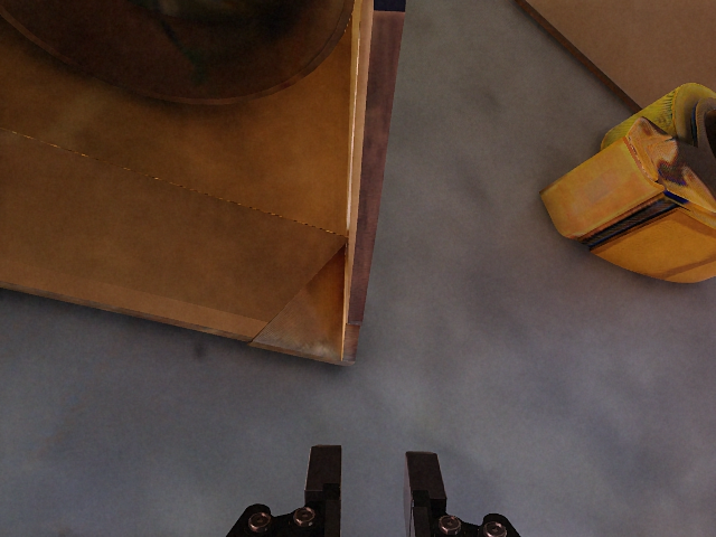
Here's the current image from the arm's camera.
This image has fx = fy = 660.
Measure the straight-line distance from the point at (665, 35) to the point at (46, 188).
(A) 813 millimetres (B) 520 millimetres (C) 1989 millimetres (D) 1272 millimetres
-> (B)
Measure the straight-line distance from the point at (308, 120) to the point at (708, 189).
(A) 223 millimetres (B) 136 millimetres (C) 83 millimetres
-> (A)
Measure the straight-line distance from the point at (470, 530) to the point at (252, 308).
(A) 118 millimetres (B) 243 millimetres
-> (A)
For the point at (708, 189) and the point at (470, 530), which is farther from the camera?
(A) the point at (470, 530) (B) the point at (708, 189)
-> (B)
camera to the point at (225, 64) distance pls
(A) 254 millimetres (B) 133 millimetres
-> (A)
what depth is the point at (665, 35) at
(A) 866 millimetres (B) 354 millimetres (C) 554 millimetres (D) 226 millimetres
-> (C)
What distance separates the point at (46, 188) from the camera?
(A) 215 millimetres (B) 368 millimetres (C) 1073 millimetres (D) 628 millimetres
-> (A)
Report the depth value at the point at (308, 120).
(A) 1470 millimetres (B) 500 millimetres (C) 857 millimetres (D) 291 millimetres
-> (D)
